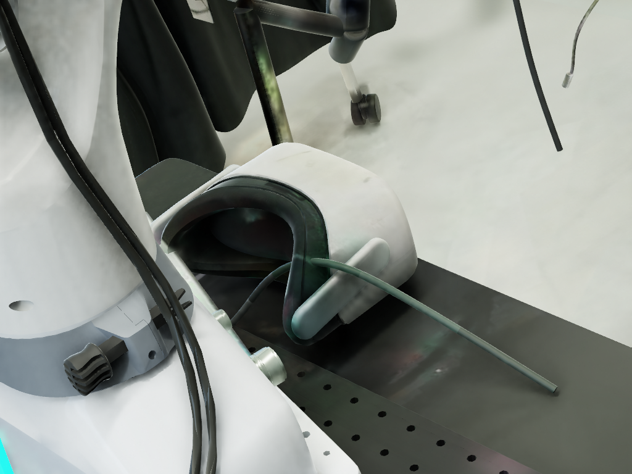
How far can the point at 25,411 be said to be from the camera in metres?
0.832

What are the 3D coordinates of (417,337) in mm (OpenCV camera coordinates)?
(70, 69, 1052)

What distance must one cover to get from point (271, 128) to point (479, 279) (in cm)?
121.7

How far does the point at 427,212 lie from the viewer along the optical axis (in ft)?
8.346

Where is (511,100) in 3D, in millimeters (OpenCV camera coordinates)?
(354, -246, 2770)

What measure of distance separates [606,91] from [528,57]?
1554 mm

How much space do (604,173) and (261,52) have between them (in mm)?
1462

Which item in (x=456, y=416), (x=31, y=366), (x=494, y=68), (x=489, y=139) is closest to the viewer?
(x=31, y=366)

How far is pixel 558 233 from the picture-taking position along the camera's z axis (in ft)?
7.923

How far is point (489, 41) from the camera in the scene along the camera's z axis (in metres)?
2.968

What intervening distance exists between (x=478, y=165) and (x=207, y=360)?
1833 mm

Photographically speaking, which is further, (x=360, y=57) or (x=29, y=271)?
(x=360, y=57)

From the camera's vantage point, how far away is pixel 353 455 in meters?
0.955

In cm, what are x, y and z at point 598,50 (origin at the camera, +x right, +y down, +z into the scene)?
(52.4, -34.7, 284.7)

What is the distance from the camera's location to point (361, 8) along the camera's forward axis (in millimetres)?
1224

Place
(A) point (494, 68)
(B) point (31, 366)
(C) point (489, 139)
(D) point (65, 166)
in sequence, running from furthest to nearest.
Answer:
(A) point (494, 68)
(C) point (489, 139)
(B) point (31, 366)
(D) point (65, 166)

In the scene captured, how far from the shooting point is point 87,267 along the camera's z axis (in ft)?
2.590

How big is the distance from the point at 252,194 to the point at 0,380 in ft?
0.983

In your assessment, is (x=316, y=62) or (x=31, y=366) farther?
(x=316, y=62)

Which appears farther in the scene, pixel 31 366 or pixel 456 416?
pixel 456 416

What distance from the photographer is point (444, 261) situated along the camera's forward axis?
2421 millimetres

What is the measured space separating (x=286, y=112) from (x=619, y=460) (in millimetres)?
2050

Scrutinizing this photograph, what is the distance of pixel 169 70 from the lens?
2164 millimetres
